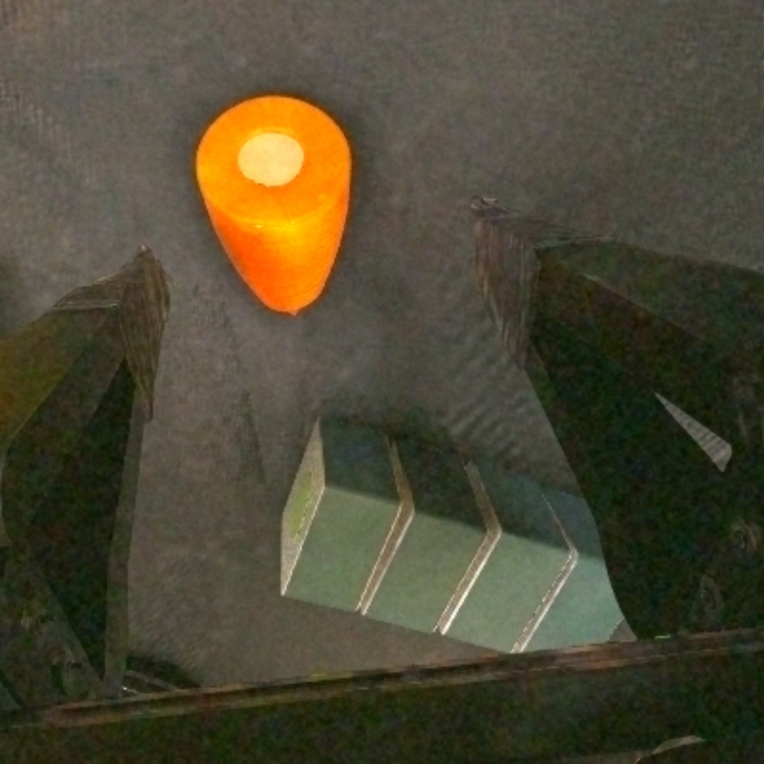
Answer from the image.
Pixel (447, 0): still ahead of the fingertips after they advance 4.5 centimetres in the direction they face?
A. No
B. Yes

B.

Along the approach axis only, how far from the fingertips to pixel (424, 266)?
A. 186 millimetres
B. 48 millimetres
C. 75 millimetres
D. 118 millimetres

B.

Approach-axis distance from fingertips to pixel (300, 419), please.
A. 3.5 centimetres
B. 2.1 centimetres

A.

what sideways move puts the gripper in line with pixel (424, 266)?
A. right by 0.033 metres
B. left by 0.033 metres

A.

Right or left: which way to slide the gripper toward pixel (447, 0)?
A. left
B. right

B.

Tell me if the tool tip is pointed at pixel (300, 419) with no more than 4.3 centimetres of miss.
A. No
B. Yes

A.

